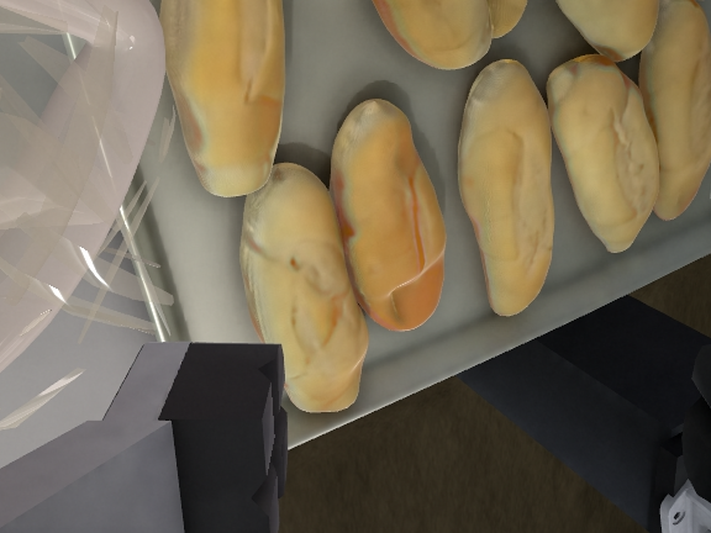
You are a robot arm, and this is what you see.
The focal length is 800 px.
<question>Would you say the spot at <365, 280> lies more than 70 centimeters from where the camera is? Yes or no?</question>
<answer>No.</answer>
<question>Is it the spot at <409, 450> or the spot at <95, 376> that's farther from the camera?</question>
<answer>spot at <409, 450></answer>
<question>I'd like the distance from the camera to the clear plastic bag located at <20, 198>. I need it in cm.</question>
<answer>15.5</answer>
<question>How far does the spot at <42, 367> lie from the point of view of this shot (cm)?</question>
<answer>39.4</answer>
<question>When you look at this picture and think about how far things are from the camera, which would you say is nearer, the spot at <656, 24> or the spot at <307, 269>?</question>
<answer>spot at <307, 269></answer>
